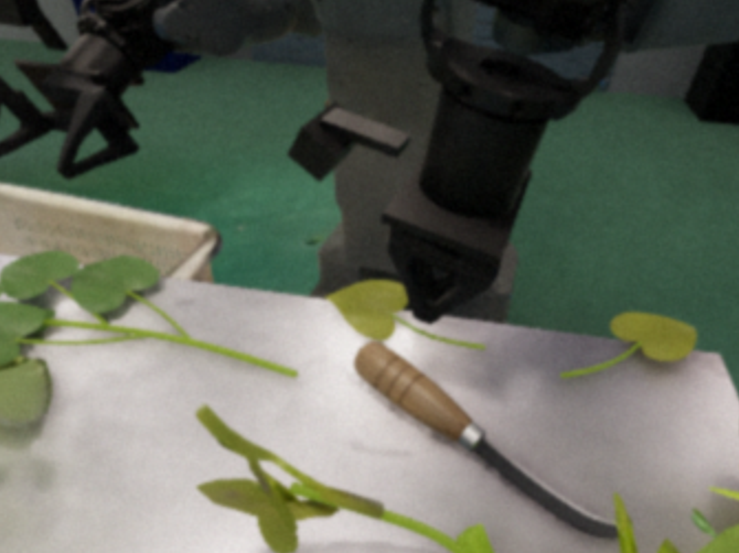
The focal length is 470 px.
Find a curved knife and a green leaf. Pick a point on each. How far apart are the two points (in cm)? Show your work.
Curved knife: pixel (407, 386), depth ≈ 28.9 cm
Green leaf: pixel (367, 307), depth ≈ 36.4 cm
Difference across the image ≈ 6.0 cm
Depth difference = 36.4 - 28.9 = 7.5 cm
Total distance = sqrt(difference across the image^2 + depth difference^2) = sqrt(6.0^2 + 7.5^2) = 9.6 cm
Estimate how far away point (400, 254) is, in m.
0.277
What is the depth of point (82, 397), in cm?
30.6
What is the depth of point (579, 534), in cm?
25.2
